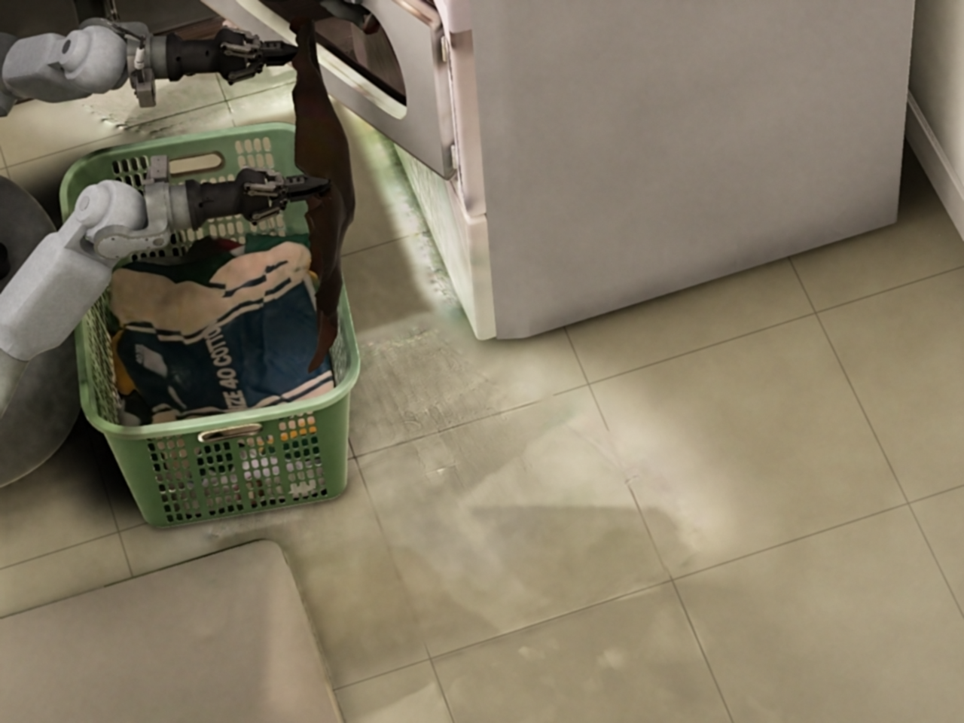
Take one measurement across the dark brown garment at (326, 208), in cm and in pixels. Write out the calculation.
Real span ≈ 47.5 cm
Endpoints: (314, 19), (335, 339)
Apparent span = sqrt((335 - 314)^2 + (339 - 19)^2) = 321 px
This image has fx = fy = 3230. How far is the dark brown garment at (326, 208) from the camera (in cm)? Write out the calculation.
Depth = focal length * real span / apparent span = 3230 * 47.5 / 321 = 478.0 cm
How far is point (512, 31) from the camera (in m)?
4.543
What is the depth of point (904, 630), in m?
4.799
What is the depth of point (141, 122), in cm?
545.6
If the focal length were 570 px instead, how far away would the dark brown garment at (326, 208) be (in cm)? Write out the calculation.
Depth = focal length * real span / apparent span = 570 * 47.5 / 321 = 84.3 cm
